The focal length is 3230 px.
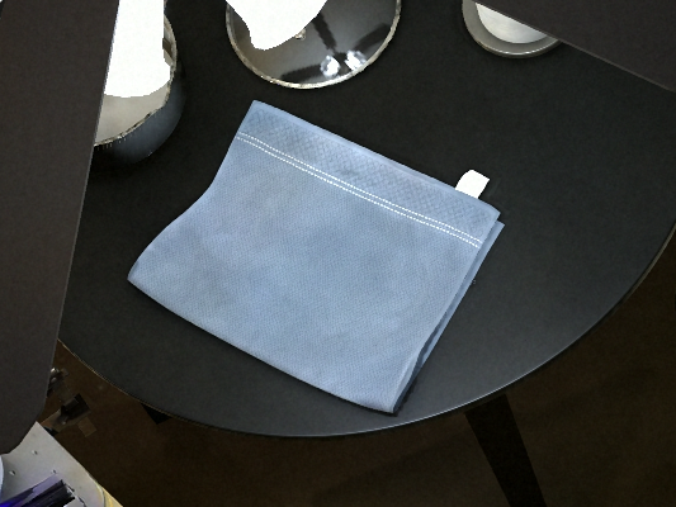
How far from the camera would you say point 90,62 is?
2.929 m

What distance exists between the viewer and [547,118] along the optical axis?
4.459m

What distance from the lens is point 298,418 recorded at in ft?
14.285

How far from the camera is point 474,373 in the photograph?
4.331m

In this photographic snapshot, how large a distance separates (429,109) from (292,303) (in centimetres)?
33.9

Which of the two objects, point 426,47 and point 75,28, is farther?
point 426,47

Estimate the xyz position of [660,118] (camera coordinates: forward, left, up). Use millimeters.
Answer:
(4426, -442, 185)

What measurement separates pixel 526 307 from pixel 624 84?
0.353 m

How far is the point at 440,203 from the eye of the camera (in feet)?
14.549

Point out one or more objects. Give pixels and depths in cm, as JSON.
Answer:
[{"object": "blue towel", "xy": [310, 273], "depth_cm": 443.1}, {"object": "paper towel holder", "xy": [473, 14], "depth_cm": 452.9}]

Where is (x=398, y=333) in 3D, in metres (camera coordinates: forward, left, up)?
(4.361, -0.082, -0.109)

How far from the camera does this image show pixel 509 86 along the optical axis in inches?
176.76

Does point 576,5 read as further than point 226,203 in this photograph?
No

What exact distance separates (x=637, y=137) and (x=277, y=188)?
0.504 meters

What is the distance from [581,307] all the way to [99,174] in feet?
2.373

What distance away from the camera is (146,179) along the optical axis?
454.2 centimetres

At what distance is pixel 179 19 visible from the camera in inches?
182.40
